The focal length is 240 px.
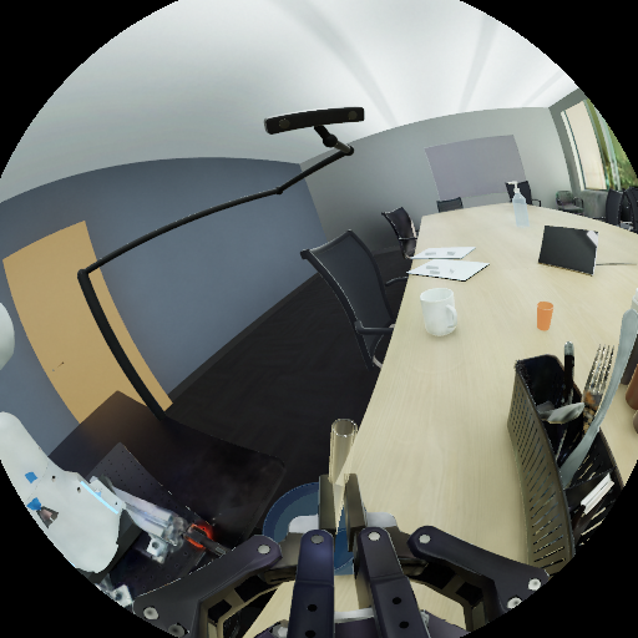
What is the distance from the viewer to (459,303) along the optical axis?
1.951ft

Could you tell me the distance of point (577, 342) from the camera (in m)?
0.273

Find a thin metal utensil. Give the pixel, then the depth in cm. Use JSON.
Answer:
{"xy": [568, 395], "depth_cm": 11.9}

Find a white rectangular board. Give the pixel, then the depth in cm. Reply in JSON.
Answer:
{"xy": [444, 268], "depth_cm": 86.5}

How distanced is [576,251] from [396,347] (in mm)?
751

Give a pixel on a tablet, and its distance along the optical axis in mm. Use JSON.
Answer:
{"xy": [555, 251], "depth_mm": 533}

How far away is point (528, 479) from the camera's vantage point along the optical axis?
13.9 centimetres

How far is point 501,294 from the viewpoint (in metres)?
0.543

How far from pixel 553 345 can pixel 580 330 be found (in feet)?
0.321

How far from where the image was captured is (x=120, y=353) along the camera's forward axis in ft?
1.451

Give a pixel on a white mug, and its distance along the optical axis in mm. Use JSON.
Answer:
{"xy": [438, 318], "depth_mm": 475}

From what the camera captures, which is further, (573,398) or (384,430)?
(384,430)

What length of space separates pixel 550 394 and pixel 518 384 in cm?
7.0

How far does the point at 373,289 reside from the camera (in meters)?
1.115

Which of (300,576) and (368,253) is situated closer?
(300,576)

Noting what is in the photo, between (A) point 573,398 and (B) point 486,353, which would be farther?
(B) point 486,353

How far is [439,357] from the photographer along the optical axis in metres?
0.438

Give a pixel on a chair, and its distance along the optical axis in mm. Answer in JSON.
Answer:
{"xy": [353, 279], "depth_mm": 1006}

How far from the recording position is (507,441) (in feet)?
0.721

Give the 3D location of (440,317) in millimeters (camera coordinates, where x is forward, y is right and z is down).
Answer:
(471, 261, -4)

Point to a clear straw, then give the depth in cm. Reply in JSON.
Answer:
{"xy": [342, 449], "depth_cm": 8.0}

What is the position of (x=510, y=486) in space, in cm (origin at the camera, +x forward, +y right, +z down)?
(16.7, 22.3, 19.5)

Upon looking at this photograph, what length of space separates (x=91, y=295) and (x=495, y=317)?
38.09 inches
